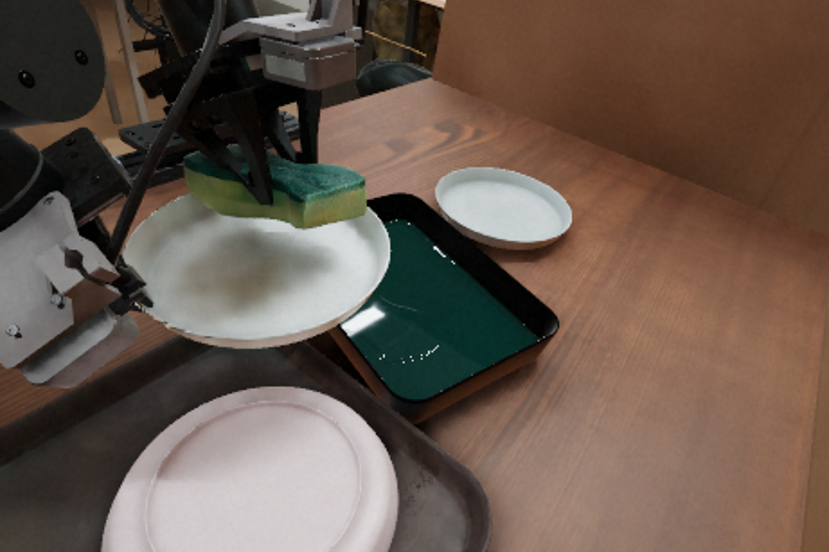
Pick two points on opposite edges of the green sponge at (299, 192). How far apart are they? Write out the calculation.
Physical size ≈ 12.9 cm
Endpoints: (185, 171), (366, 205)
Size in the image = √((366 − 185)² + (205 − 171)²) = 184 px
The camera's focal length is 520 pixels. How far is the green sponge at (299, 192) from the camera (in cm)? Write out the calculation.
Distance = focal length × physical size / size in the image = 520 × 12.9 / 184 = 36.5 cm
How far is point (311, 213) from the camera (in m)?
0.344
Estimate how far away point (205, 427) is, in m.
0.366
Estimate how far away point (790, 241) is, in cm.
79.0
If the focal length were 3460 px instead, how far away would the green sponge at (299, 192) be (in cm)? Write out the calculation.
Distance = focal length × physical size / size in the image = 3460 × 12.9 / 184 = 242.6 cm
